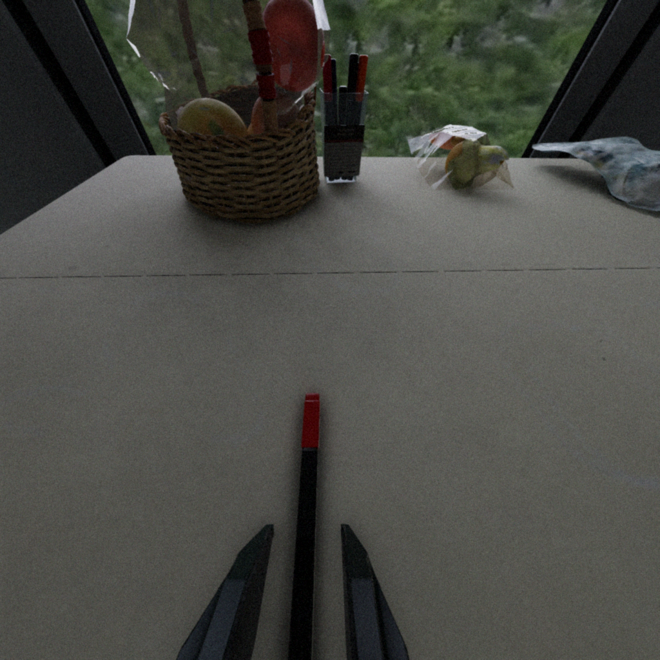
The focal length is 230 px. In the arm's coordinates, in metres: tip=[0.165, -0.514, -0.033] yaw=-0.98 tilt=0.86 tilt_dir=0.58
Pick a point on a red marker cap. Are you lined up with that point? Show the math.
Red marker cap: at (307, 439)
Spot straight below the gripper: (309, 526)
Gap right in the image ≈ -0.003 m
Gap up in the image ≈ 0.041 m
Image right, in the arm's axes = (cos(yaw), sin(yaw)) = (cos(-0.98), sin(-0.98)) = (0.557, -0.830)
Image up, in the arm's axes = (-sin(yaw), cos(yaw)) = (0.830, 0.557)
Move = gap right × image right + gap up × image up = -0.003 × (0.557, -0.830) + 0.041 × (0.830, 0.557) = (0.032, 0.025) m
Goal = tip + move = (0.165, -0.514) + (0.032, 0.025) = (0.197, -0.489) m
Distance to move = √(0.032² + 0.025²) = 0.041 m
Lined up (within 0.02 m)? 0.041 ≥ 0.02, so no
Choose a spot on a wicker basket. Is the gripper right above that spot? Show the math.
Wicker basket: at (271, 170)
Spot straight below the gripper: (309, 526)
Gap right in the image ≈ -0.064 m
Gap up in the image ≈ 0.338 m
Image right, in the arm's axes = (cos(yaw), sin(yaw)) = (cos(-0.98), sin(-0.98)) = (0.557, -0.830)
Image up, in the arm's axes = (-sin(yaw), cos(yaw)) = (0.830, 0.557)
Move = gap right × image right + gap up × image up = -0.064 × (0.557, -0.830) + 0.338 × (0.830, 0.557) = (0.245, 0.241) m
Goal = tip + move = (0.165, -0.514) + (0.245, 0.241) = (0.410, -0.273) m
Distance to move = √(0.245² + 0.241²) = 0.344 m
Lined up (within 0.02 m)? 0.344 ≥ 0.02, so no
